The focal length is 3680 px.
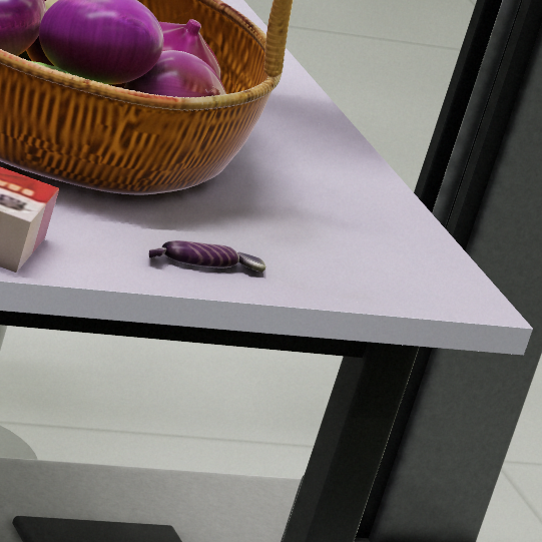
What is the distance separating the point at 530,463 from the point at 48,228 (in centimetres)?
174.5

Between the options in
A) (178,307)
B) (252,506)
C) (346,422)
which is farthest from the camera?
(252,506)

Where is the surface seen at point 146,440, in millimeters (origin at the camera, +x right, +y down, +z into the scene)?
(-128, 174, 3792)

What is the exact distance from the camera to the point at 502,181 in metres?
2.940

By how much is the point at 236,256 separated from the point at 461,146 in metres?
0.647

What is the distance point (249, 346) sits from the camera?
239.6cm

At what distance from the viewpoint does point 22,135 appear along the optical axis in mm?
2371

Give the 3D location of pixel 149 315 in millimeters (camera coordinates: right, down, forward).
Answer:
(-76, 27, 2292)

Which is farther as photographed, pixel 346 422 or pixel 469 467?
pixel 469 467

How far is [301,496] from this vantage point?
8.185 feet

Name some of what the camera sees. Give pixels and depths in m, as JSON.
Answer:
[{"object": "purple onion", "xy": [98, 41], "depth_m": 2.361}, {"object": "wicker handbasket", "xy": [121, 152], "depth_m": 2.373}, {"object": "purple candy", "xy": [219, 257], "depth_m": 2.342}]

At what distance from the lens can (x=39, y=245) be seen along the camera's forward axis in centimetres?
230.3

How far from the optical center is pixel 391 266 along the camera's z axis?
243.5 cm

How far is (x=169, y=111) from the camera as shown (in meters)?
2.361

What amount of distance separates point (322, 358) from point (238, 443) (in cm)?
28.1

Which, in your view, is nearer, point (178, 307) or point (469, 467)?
point (178, 307)

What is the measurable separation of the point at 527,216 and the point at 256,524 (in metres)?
0.437

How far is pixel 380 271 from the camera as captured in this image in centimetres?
242.4
